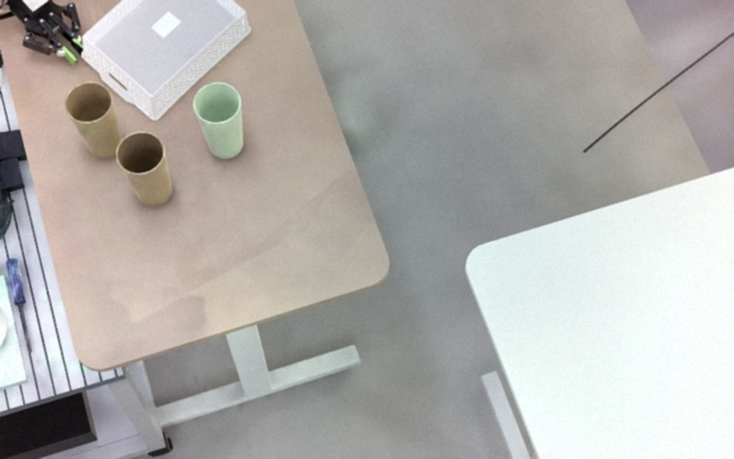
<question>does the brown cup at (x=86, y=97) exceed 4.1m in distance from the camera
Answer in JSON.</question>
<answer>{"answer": false}</answer>
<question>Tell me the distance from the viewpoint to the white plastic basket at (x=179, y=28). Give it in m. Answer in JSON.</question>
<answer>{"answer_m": 2.3}</answer>
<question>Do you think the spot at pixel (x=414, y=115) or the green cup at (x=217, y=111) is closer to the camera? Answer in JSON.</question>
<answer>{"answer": "green cup at (x=217, y=111)"}</answer>
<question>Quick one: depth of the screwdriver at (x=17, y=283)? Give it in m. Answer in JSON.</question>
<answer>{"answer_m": 2.3}</answer>
